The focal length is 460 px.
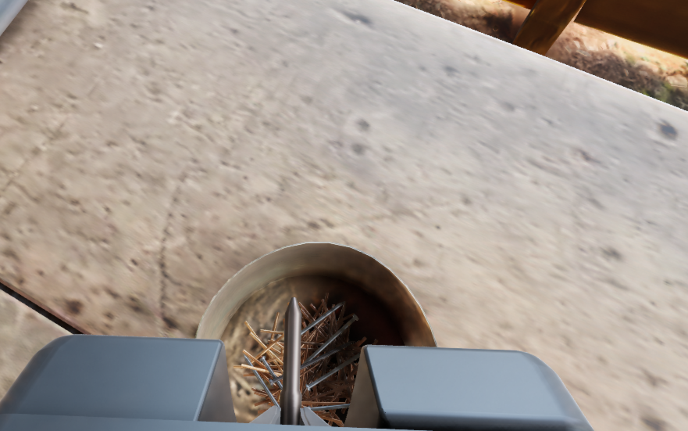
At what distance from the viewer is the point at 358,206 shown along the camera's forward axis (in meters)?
0.287

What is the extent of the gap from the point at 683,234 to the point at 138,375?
0.340 m

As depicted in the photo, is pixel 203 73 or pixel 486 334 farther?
pixel 203 73

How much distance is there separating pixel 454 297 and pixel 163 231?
0.175m

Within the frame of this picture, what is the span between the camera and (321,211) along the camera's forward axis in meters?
0.283

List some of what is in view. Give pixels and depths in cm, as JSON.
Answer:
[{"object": "grey metal punch", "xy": [292, 412], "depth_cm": 14.8}]

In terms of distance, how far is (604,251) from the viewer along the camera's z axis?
0.955 ft

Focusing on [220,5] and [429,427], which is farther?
[220,5]

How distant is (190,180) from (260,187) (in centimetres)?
4.5

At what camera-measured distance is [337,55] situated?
0.335 meters

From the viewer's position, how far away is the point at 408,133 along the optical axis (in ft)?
1.026

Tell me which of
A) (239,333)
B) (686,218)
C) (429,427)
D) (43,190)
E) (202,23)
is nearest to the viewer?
(429,427)

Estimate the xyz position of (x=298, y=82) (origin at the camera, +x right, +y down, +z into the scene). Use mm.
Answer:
(-33, -93, 322)

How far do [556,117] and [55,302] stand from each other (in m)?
0.338

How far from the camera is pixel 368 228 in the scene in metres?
0.282

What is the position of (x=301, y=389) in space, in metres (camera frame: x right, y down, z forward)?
(-0.023, 0.090, 0.234)

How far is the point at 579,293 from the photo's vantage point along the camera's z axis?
10.97 inches

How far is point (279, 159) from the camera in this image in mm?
295
